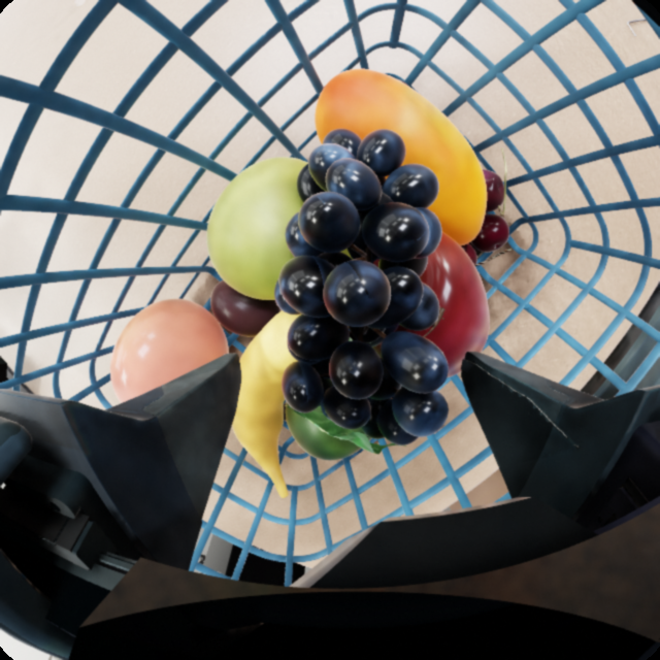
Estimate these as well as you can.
Which lies at a shorter distance from the camera: the spot at pixel x=341, y=134 or the spot at pixel x=523, y=487? Answer: spot at pixel x=523, y=487
Estimate the camera's range to the black grapes located at x=345, y=291. Use mm. Number only. Answer: 69
please estimate depth for the blue plastic basket located at x=113, y=123
Use mm. Number only. Answer: 62
The spot at pixel x=116, y=360 closer than the spot at pixel x=114, y=129? Write 1 for yes and 0 for no. Answer: 0
Is it the spot at pixel x=325, y=70 or the spot at pixel x=570, y=223 that's closer to the camera? Answer: spot at pixel x=325, y=70
Please determine how far apart the black grapes located at x=345, y=291 and the blue plastic basket located at x=113, y=123 are. Use mm. Number only. Answer: 83
